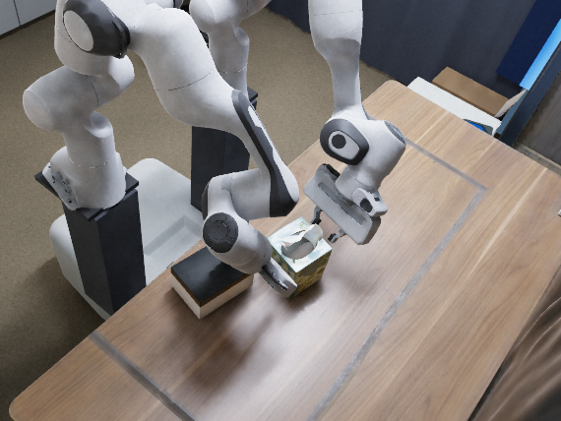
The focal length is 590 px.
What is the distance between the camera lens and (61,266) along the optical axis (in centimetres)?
218.4

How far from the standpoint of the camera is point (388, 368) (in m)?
1.321

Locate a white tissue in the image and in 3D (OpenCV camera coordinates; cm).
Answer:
(313,237), at (7.6, 6.3, 136.5)

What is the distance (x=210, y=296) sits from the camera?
4.205ft

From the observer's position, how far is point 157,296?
4.448 ft

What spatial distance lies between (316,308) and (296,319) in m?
0.057

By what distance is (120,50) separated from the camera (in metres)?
0.950

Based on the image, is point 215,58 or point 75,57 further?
point 215,58

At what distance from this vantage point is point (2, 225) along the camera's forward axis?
2454 mm

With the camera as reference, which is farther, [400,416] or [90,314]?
[90,314]

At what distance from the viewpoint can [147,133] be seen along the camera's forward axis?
289.2 cm

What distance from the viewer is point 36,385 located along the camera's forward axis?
46.98 inches

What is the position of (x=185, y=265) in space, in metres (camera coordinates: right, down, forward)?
(-0.214, 0.123, 1.323)

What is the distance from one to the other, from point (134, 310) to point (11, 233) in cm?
136.8

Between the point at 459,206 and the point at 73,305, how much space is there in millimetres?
1487

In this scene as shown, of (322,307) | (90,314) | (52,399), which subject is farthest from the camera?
(90,314)

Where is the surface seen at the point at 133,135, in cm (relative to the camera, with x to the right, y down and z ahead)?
(-71.8, -36.7, 287.2)

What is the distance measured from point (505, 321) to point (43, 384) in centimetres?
106.3
